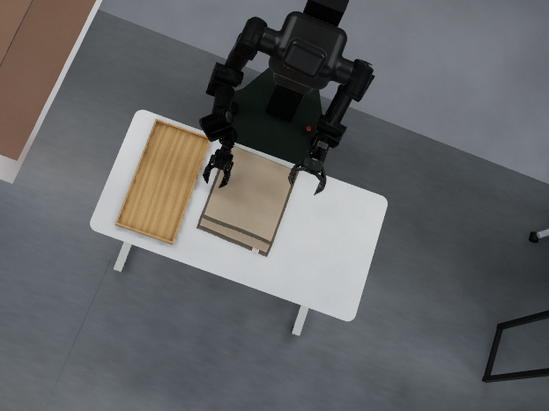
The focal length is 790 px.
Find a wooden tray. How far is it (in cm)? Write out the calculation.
Position in the image: (150, 210)
Edge pixels: (144, 232), (181, 130)
Size in the image = sqrt((181 - 144)**2 + (232 - 130)**2) = 109 px
Physical size ~ 48.7 cm
Distance = focal length * physical size / size in the image = 790 * 48.7 / 109 = 353.0 cm
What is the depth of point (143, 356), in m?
3.99
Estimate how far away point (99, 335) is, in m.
3.99
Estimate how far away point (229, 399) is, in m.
3.98
